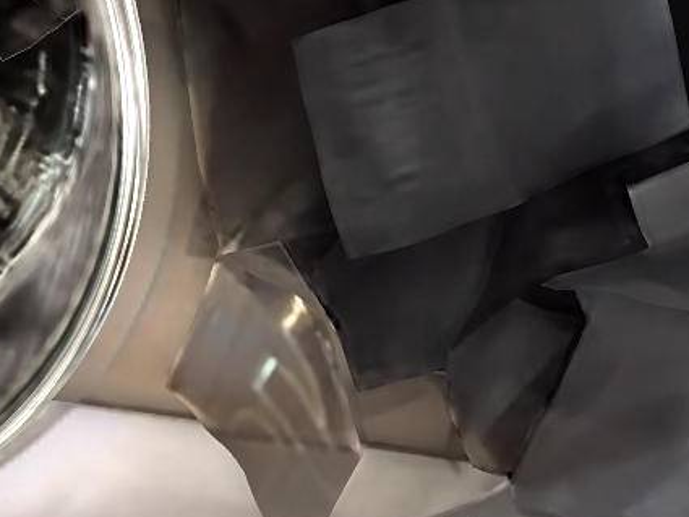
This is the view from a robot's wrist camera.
1. Are the camera and the dark grey rectangular sheet at (587, 34) separated by more than 40 cm?
no
2. Are the camera and the spot at pixel (394, 386) separated by more than 15 cm?
yes
3. Are the camera and the spot at pixel (349, 170) separated by more than 20 cm?
yes
